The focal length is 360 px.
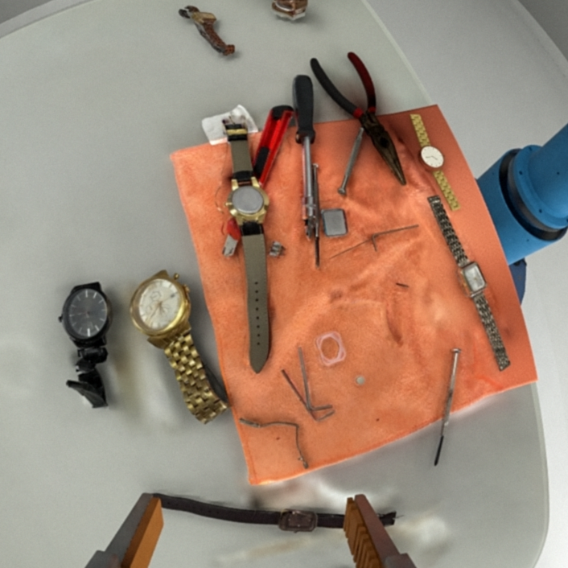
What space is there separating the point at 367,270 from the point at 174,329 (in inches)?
6.15

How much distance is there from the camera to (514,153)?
486mm

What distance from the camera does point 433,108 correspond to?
0.330m

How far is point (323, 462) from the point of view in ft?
0.834

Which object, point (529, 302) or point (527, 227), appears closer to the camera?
point (527, 227)

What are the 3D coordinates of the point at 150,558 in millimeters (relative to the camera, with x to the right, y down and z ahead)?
(-42, 93, 91)

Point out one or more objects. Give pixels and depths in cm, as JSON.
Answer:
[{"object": "small screwdriver", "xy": [449, 398], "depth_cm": 26.3}, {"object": "black watch", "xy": [94, 304], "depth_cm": 25.2}, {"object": "big gold watch", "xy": [157, 312], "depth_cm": 25.0}, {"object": "leather strap watch", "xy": [244, 199], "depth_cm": 27.1}]

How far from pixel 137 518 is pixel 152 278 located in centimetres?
18.8

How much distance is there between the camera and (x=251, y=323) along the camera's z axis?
27.0 centimetres

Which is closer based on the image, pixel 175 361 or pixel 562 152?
pixel 175 361

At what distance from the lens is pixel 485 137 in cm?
124.4

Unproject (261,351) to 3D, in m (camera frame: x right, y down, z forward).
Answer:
(-0.016, 0.050, 0.265)

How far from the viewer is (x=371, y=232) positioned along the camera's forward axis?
0.296 meters

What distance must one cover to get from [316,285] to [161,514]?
0.670 feet

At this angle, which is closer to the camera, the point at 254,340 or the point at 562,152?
the point at 254,340

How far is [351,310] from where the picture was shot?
0.281 meters

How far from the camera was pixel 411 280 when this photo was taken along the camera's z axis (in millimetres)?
289

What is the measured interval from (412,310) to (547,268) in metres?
1.257
